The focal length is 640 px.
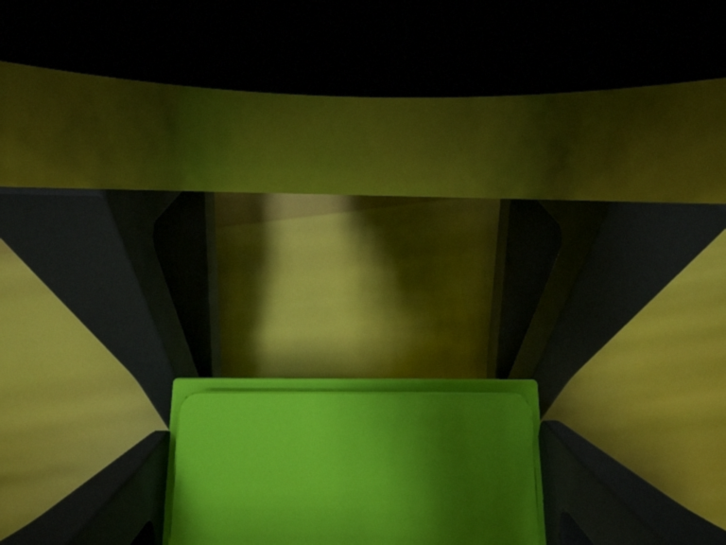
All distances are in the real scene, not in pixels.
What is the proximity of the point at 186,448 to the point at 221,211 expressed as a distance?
0.085 m

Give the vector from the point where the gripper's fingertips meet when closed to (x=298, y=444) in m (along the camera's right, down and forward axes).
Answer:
(-0.009, -0.004, -0.008)

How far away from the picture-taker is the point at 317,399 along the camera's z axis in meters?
0.105

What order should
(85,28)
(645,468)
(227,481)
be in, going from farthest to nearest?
1. (645,468)
2. (227,481)
3. (85,28)

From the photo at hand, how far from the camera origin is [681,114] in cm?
1.8

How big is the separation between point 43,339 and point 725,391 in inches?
6.89

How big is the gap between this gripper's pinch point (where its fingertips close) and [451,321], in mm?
63

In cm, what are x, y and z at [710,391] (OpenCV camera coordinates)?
(8.8, 3.0, 16.2)

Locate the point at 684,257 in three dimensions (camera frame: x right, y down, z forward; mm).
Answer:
(49, -2, 97)

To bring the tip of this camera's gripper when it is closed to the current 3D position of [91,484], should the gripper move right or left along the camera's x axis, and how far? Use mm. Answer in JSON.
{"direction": "left", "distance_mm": 36}

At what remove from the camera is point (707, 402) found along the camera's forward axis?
162mm

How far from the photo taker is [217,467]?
102mm

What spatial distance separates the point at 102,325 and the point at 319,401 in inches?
1.48

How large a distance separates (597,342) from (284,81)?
0.295 feet

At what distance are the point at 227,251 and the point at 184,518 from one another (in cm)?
8.4

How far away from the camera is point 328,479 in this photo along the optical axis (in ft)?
0.335

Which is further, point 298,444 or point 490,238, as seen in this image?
point 490,238

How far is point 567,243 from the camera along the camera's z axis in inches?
4.15

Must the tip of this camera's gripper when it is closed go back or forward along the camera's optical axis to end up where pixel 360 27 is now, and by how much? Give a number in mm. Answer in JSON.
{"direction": "back", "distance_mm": 74}

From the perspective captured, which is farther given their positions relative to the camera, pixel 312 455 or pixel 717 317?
pixel 717 317

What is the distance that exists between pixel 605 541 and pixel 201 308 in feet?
0.301

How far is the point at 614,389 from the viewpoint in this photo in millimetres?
162

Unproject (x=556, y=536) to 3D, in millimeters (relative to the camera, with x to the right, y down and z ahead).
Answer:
(30, 41, 99)

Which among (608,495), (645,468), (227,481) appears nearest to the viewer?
(608,495)

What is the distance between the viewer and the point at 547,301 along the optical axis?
113 mm

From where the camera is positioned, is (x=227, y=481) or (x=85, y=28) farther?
(x=227, y=481)

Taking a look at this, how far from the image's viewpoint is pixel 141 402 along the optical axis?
0.523 feet
